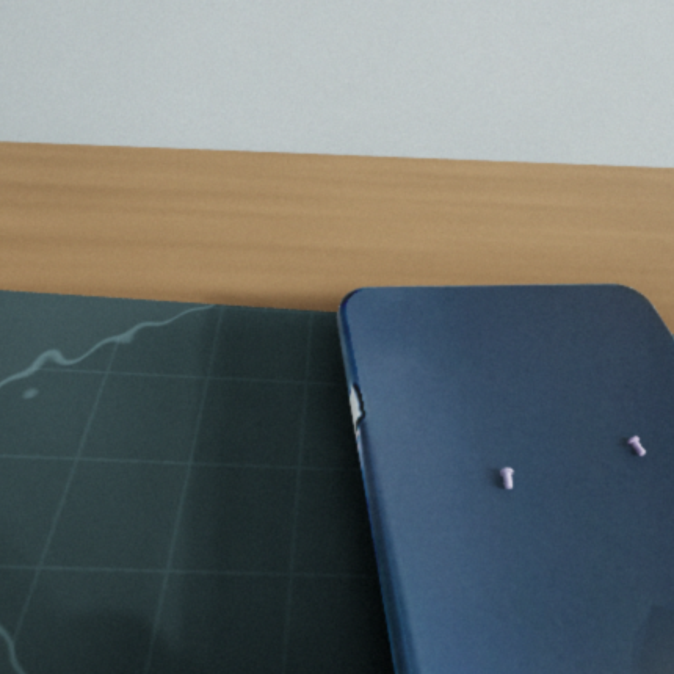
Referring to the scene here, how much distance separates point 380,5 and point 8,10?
0.144 metres

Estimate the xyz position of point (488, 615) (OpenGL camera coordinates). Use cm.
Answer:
(2.3, -4.3, -9.3)

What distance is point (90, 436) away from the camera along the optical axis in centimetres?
14.1

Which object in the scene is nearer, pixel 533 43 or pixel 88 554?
pixel 88 554

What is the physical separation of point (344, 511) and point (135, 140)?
227 mm

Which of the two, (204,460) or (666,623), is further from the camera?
(204,460)

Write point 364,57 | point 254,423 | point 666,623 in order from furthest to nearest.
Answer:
point 364,57 > point 254,423 > point 666,623

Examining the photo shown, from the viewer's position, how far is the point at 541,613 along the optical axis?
9.4 cm

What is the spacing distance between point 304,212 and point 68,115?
5.72 inches

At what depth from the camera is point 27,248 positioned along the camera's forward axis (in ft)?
0.605

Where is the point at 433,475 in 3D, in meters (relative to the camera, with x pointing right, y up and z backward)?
(0.017, -0.025, -0.109)

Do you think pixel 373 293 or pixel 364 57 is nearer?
pixel 373 293

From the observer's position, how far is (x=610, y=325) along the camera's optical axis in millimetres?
141

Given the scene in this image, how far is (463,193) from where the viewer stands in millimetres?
215

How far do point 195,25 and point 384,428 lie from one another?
0.213 meters

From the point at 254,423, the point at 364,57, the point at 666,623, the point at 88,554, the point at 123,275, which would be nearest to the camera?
the point at 666,623

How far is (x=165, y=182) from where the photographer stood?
209 mm

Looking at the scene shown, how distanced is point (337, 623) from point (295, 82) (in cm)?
23.4

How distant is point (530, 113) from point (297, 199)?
0.506ft

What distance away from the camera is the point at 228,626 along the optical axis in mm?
115

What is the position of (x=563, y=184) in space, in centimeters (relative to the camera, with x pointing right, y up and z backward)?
(8.3, 5.6, -22.3)

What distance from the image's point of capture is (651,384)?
130 millimetres

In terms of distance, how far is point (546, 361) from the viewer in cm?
13.1
